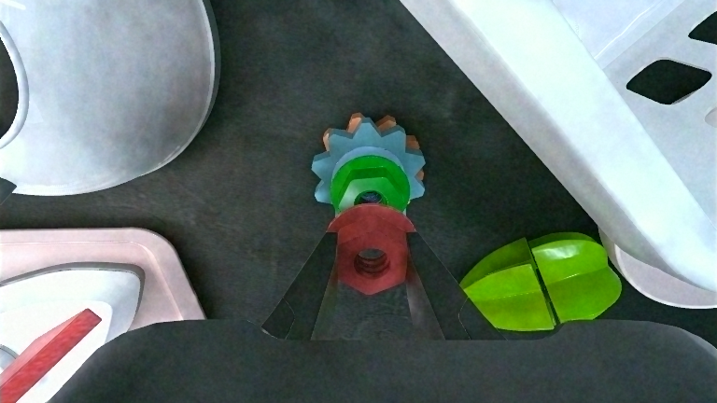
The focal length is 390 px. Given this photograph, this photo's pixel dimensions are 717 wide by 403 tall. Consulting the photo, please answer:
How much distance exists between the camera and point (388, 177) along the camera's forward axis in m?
0.16

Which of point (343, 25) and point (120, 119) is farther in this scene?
point (343, 25)

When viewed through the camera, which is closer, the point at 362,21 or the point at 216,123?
the point at 362,21

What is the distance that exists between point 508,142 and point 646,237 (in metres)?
0.12

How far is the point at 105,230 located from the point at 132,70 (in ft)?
0.36

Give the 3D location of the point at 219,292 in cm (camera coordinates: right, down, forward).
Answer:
(-8.3, 5.4, 23.5)

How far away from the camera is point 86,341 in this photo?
21.2cm

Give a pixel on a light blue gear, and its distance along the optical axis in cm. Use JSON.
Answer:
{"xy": [394, 133], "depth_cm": 17.1}

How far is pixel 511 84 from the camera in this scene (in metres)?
0.07

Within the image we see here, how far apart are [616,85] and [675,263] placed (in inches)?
4.04

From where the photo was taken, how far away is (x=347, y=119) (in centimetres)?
18.6

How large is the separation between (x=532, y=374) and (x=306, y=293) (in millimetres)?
89

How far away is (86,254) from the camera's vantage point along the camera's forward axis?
21.7cm

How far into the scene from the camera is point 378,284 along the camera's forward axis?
5.29 inches

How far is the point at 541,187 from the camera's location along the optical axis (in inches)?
7.97

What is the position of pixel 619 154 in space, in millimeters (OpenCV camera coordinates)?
(48, -9, 72)

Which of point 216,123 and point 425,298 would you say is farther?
point 216,123

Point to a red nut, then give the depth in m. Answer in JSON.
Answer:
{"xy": [358, 223], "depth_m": 0.132}

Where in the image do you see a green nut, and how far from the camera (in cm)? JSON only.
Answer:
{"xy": [375, 170], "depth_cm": 15.9}

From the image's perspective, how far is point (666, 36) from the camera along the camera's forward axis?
153 mm
